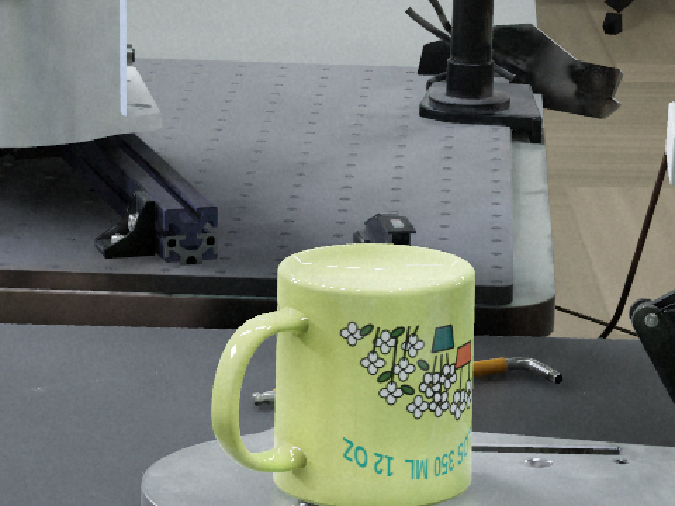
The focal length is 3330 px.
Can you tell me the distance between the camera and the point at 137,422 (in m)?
1.592

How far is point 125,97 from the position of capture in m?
1.936

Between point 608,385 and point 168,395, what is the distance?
0.723 feet

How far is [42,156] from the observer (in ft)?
6.742

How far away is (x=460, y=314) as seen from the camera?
139.9cm

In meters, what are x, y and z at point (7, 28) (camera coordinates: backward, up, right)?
(-1.886, 0.127, -0.186)

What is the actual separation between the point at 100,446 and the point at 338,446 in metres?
0.193

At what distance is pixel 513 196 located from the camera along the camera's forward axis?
6.719ft

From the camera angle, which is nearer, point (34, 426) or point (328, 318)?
point (328, 318)

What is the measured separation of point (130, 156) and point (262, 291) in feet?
0.643

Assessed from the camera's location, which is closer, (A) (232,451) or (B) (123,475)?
(A) (232,451)

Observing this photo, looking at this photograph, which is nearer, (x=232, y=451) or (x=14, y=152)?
(x=232, y=451)

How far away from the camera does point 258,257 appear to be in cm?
184.5

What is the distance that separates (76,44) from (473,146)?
32.9 centimetres

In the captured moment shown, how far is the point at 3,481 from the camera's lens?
4.922ft

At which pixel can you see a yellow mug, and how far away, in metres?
(352, 373), 1.386 metres

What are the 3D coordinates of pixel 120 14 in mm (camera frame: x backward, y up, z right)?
(-1927, 138, -125)

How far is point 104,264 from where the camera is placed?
1823 millimetres
